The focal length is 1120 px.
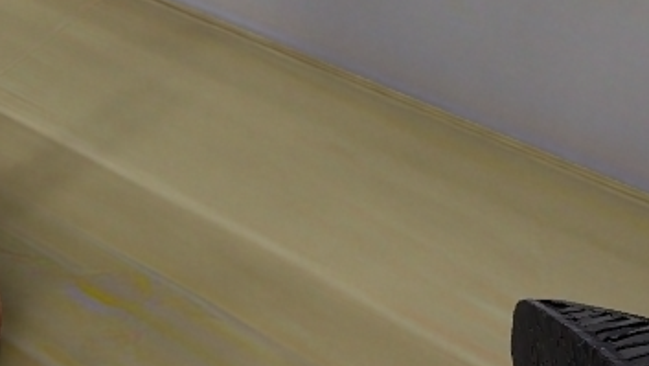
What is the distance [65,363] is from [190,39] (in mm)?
187

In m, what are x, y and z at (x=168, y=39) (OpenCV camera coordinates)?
(-0.067, -0.062, 0.478)

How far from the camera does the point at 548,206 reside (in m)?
0.403

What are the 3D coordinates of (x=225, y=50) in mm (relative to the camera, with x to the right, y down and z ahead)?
(-42, -56, 473)

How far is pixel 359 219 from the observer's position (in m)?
0.393

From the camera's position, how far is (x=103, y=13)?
0.493 m

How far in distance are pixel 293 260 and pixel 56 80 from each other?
14.2 cm

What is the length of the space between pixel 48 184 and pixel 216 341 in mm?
98

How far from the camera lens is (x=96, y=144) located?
0.419 m

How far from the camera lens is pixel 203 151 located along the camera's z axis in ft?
1.373

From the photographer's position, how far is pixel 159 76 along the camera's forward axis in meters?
0.456

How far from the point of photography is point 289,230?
1.267ft

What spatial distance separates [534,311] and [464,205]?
0.245m

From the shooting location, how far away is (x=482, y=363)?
34.4 cm

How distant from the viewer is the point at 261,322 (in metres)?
0.352

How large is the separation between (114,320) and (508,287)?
0.415 feet

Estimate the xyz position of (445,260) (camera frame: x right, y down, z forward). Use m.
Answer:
(0.040, 0.026, 0.379)
